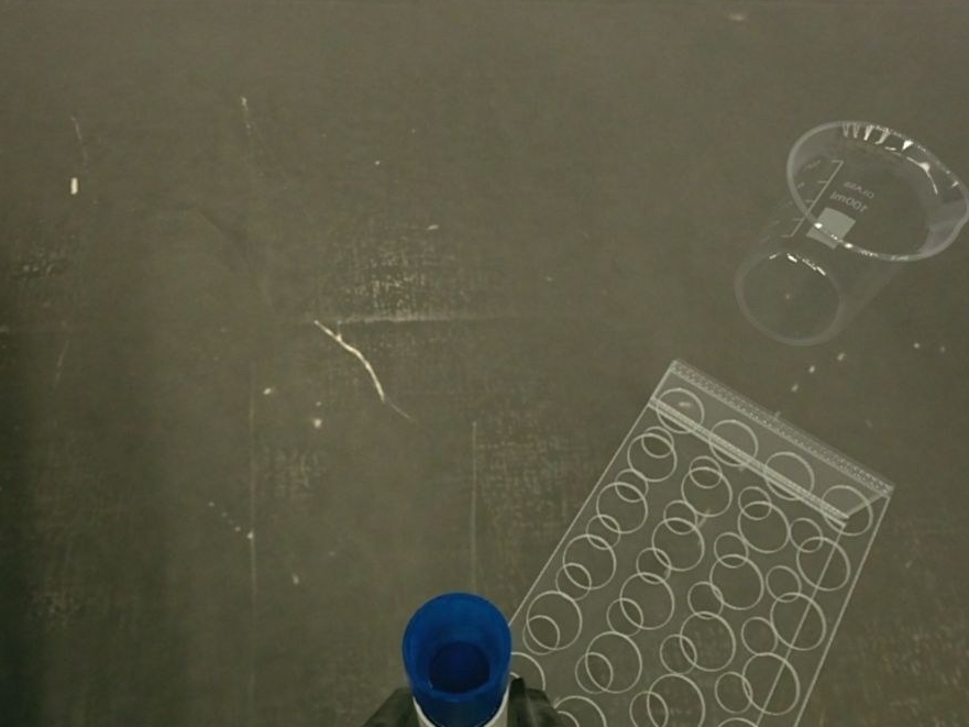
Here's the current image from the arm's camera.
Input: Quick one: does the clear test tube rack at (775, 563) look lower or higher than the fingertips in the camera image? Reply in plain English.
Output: The clear test tube rack at (775, 563) is higher in the camera image.
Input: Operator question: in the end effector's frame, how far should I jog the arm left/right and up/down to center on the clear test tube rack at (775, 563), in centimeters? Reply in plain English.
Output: To center the clear test tube rack at (775, 563) on the tool axis, the gripper moves 8.5 cm to the right and 6.7 cm down.
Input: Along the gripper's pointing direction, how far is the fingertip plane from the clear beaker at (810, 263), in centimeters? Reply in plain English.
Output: The forward offset of the clear beaker at (810, 263) from the gripper's fingertips along the gripper's pointing direction is 16.1 cm.
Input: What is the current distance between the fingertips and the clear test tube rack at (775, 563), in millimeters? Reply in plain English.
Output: The clear test tube rack at (775, 563) lies roughly 138 mm from the fingertips.
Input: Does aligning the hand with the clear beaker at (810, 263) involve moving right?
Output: yes
